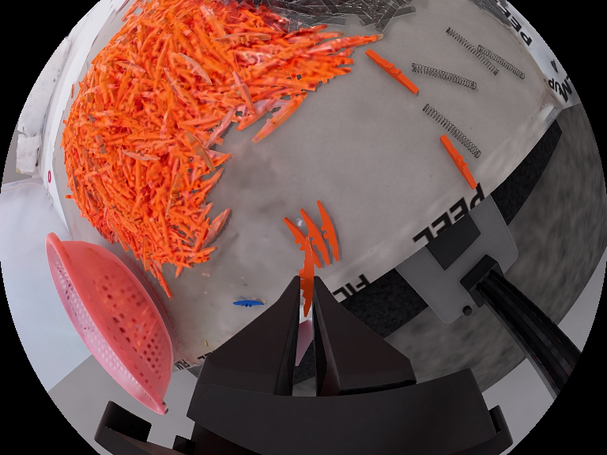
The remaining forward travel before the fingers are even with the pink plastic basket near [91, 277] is 0.2 inches.
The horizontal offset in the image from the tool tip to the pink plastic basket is 8.9 inches to the left.
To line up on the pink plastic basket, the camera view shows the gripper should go down.
